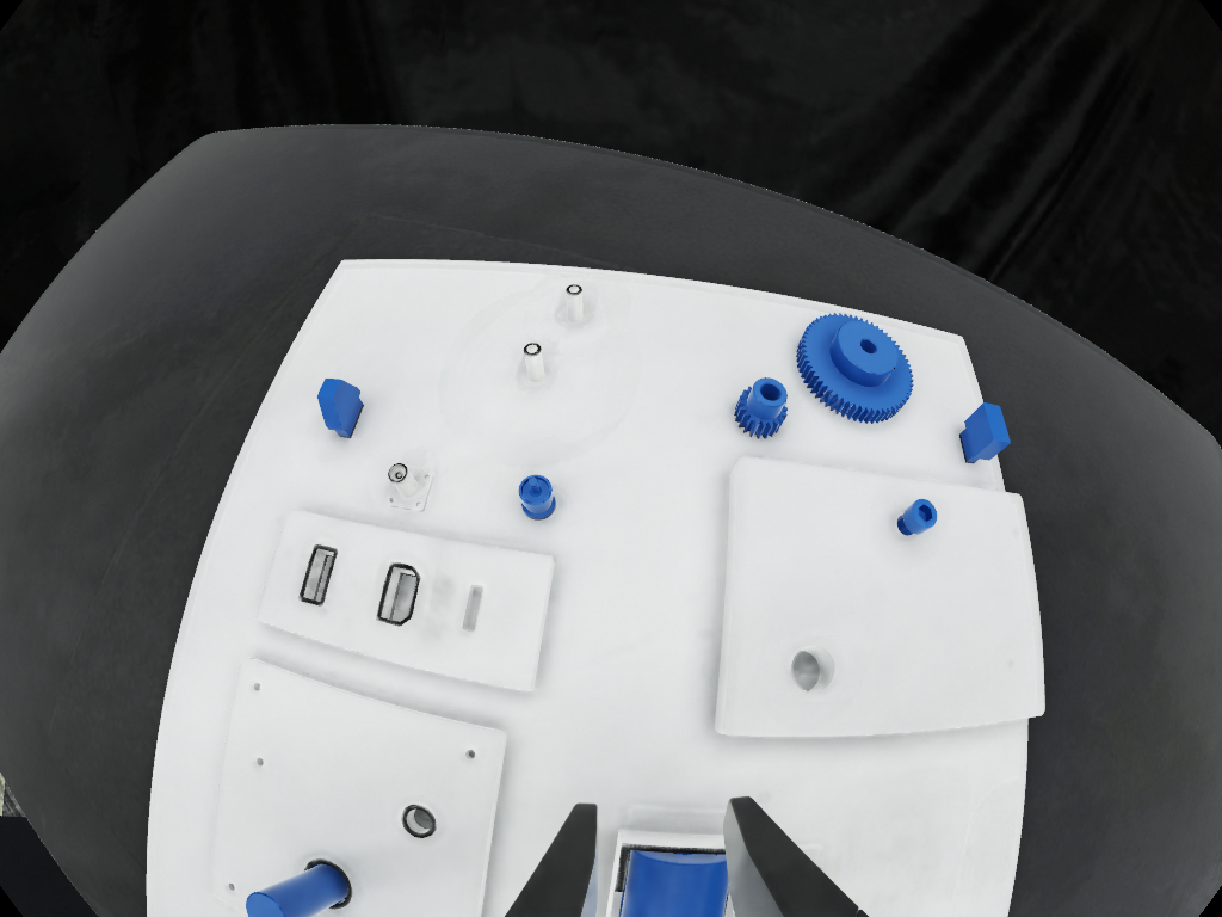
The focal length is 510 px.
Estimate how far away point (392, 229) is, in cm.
29.3
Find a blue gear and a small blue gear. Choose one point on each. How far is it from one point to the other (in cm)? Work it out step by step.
Blue gear: pixel (858, 363), depth: about 21.5 cm
Small blue gear: pixel (760, 411), depth: about 20.6 cm
Gap across the image: about 5.7 cm
Depth gap = 21.5 - 20.6 = 0.9 cm
Straight-line distance = sqrt(gap across the image^2 + depth gap^2) = sqrt(5.7^2 + 0.9^2) = 5.8 cm
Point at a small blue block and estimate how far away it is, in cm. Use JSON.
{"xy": [334, 401], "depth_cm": 19.3}
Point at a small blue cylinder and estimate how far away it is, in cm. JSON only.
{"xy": [541, 504], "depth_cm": 18.6}
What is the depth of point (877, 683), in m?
0.156
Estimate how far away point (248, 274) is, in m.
0.279
